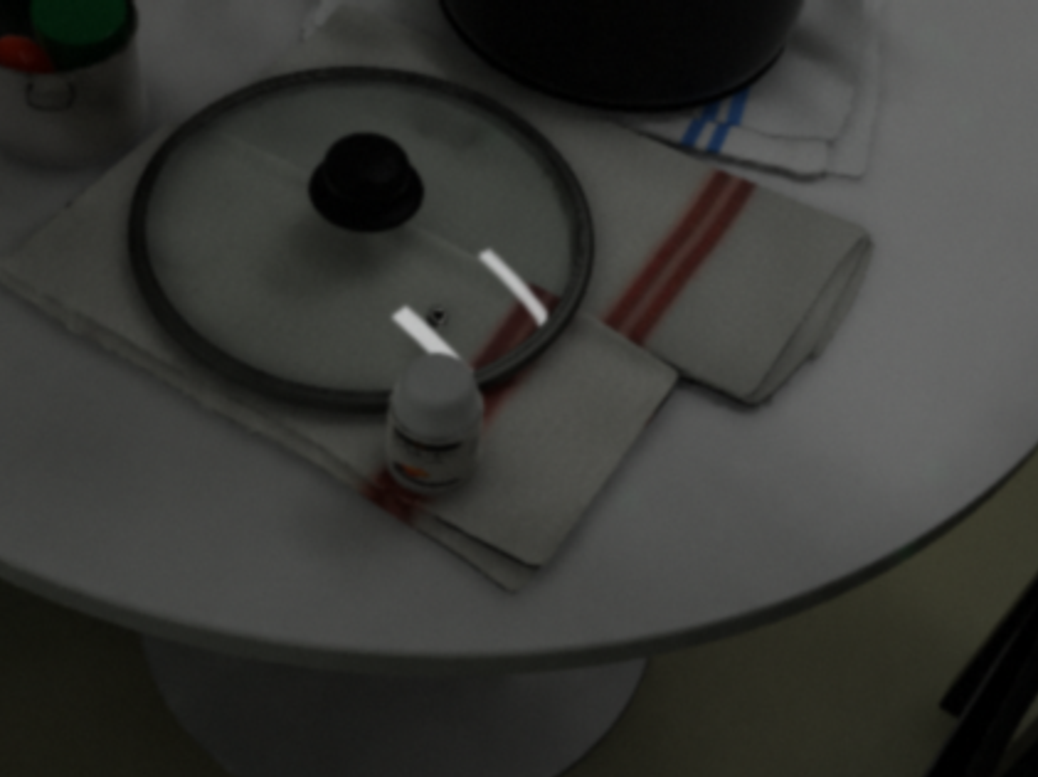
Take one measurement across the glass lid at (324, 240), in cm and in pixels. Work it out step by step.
Real span ≈ 24.4 cm
Edges: (128, 240), (593, 240)
Span in the image = 593 - 128 = 465 px
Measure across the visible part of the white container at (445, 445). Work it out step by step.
Real span ≈ 4.3 cm
Edges: (387, 441), (480, 448)
Span in the image = √((480 - 387)² + (448 - 441)²) = 93 px
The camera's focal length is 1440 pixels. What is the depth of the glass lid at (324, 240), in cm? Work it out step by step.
Distance from the camera = focal length × real span / span in the image = 1440 × 24.4 / 465 = 75.6 cm
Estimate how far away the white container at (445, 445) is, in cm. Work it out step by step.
Distance from the camera = focal length × real span / span in the image = 1440 × 4.3 / 93 = 66.6 cm
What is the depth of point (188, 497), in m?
0.680
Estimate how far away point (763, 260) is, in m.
0.805
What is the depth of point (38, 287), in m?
0.732
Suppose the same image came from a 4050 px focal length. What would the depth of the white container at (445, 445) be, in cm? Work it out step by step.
Distance from the camera = focal length × real span / span in the image = 4050 × 4.3 / 93 = 187.3 cm
